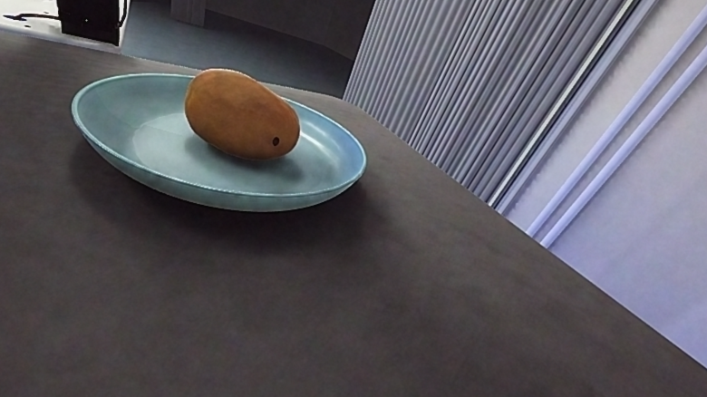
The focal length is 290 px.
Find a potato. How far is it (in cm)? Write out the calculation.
Location: (235, 103)
Opposite edges: (187, 87), (295, 146)
Size in the image = sqrt((295 - 187)^2 + (146 - 87)^2) = 123 px
True size: about 8.5 cm
Depth = focal length * true size / size in the image = 290 * 8.5 / 123 = 20.0 cm
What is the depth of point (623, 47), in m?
0.71
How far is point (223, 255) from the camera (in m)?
0.14
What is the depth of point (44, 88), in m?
0.23
